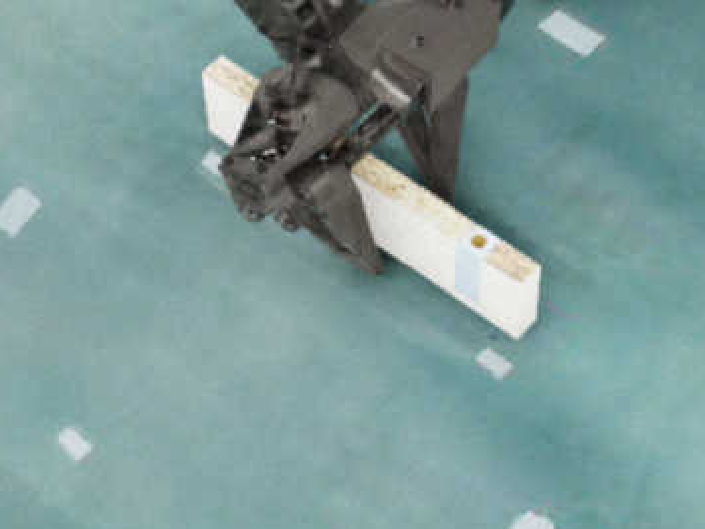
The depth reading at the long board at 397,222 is 1.12 meters.
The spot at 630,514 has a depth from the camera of 1.05 meters.
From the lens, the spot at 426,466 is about 1.07 meters away.
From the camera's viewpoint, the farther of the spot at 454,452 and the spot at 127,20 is the spot at 127,20.
